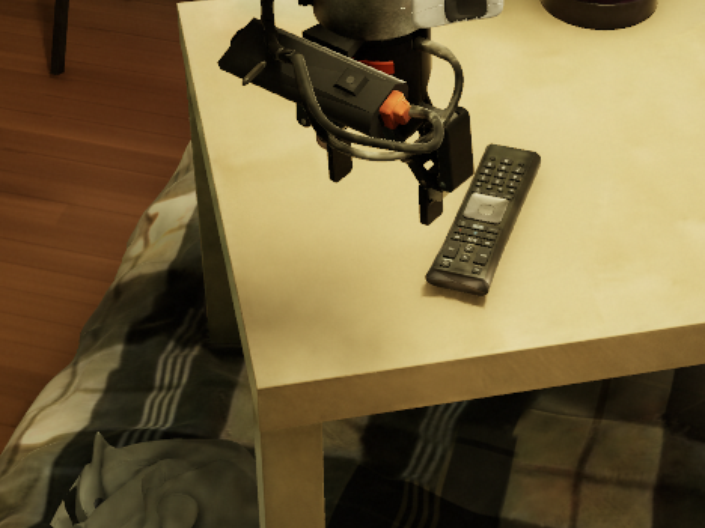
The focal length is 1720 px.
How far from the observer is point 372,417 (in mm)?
1874

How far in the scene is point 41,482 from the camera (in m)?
1.808

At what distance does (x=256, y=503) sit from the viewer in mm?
1629

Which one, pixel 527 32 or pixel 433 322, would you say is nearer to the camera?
pixel 433 322

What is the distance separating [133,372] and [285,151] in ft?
1.576

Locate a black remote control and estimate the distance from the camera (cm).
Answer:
[500,164], 149.3 cm

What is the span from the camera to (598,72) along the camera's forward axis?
5.386ft

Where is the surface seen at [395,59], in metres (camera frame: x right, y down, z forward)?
(0.029, -0.141, 1.177)

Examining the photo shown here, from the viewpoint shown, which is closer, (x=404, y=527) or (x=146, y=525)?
(x=146, y=525)

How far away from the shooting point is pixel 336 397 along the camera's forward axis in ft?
4.459

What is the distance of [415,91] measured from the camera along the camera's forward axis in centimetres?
120.3

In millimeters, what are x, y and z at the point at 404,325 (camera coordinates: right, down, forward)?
(42, 50, 1385)

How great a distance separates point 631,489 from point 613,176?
0.420 meters

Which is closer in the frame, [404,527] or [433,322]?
[433,322]

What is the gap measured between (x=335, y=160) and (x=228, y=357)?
0.680m

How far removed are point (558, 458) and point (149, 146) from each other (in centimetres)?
159.6

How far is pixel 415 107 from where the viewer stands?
43.59 inches

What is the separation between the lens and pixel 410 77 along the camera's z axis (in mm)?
1193
